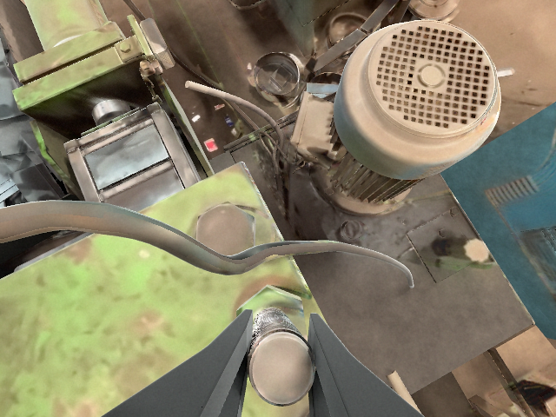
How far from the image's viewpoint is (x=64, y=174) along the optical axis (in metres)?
0.456

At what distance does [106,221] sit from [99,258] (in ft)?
0.404

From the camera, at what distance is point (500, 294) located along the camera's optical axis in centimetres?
64.0

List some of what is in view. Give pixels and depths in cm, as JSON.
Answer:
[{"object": "electric motor", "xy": [428, 79], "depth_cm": 36.4}, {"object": "screw", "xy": [281, 374], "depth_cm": 8.4}]

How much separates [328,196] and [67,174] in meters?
0.490

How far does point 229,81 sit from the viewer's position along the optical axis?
148.9cm

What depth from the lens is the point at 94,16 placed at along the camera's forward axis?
0.491 m

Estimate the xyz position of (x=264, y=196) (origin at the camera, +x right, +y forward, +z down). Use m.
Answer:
(-0.031, 0.685, -0.027)

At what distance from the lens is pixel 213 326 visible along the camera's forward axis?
185 millimetres

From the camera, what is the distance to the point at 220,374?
63 millimetres

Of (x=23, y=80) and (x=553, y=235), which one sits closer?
(x=23, y=80)

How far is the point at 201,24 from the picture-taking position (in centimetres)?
155.1

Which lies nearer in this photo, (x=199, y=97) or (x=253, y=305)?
(x=253, y=305)

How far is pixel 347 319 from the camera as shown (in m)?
0.634

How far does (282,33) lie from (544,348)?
1.634 metres

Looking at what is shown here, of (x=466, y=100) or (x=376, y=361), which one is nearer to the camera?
(x=466, y=100)

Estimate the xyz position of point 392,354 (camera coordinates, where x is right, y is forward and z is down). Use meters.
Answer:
(0.241, 0.620, 0.307)

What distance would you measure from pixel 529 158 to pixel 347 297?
787mm
